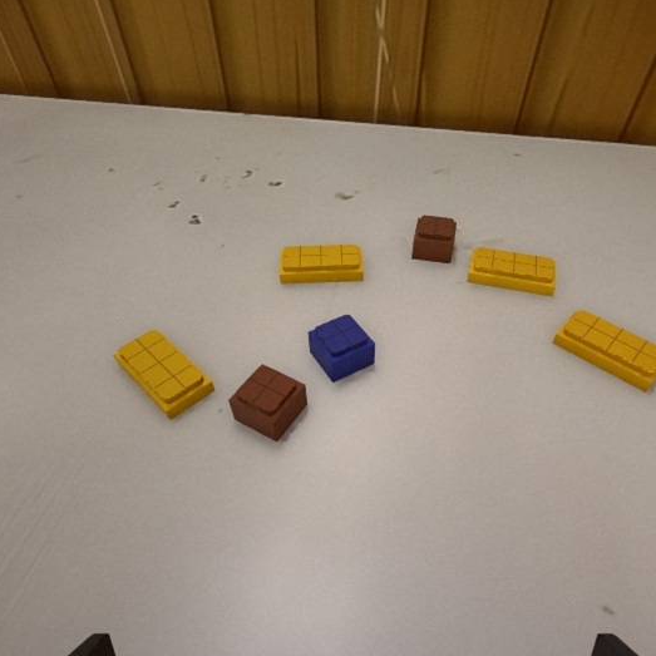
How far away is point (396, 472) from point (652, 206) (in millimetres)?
373

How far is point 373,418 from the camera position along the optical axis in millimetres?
287

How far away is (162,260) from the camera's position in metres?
0.405

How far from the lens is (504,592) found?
0.215m

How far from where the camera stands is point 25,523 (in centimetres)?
25.0

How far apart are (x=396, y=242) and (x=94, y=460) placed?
0.275 m

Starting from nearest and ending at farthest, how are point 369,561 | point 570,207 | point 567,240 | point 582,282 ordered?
point 369,561, point 582,282, point 567,240, point 570,207

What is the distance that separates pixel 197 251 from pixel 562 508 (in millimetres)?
325

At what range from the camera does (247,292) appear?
1.222ft

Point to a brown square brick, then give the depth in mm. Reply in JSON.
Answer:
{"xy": [264, 389], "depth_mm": 276}

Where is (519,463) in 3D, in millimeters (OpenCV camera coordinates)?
(107, 76, 261)

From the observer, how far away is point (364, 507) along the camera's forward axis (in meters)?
0.248

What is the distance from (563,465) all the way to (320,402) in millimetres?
144

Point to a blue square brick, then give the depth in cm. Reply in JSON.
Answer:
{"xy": [339, 336], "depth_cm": 30.3}

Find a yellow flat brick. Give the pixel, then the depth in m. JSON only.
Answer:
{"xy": [343, 257], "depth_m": 0.376}

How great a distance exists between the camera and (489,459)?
26.4 cm

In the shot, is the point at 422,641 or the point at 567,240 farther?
the point at 567,240

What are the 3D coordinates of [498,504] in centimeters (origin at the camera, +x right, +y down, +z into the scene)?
(8.9, 9.3, 24.5)

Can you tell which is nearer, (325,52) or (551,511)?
(551,511)

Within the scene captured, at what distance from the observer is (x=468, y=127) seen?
569 millimetres
